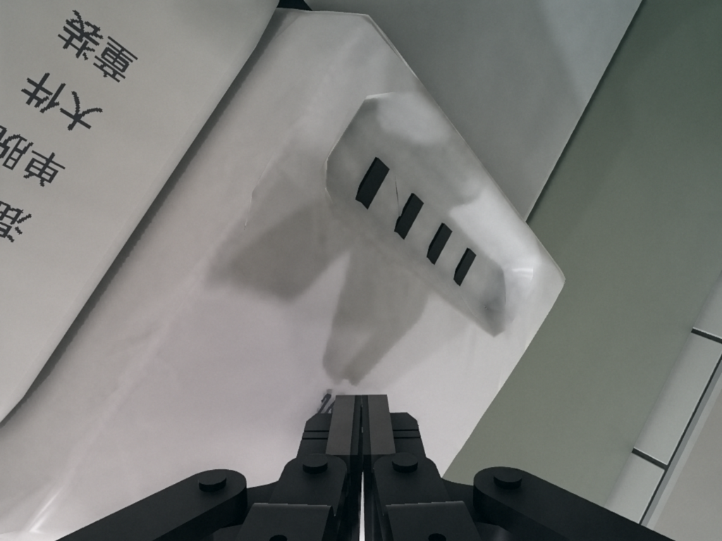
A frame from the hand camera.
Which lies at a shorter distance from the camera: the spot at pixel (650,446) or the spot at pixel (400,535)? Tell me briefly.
That would be the spot at pixel (400,535).
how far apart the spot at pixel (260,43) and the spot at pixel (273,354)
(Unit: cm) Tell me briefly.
Somewhere around 7.2 centimetres.
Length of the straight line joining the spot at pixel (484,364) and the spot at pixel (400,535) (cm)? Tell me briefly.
I get 13.8 centimetres.
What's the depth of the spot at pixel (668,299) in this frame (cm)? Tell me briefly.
51.1 centimetres from the camera.
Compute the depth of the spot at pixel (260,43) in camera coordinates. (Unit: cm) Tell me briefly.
Looks like 13.2 centimetres.
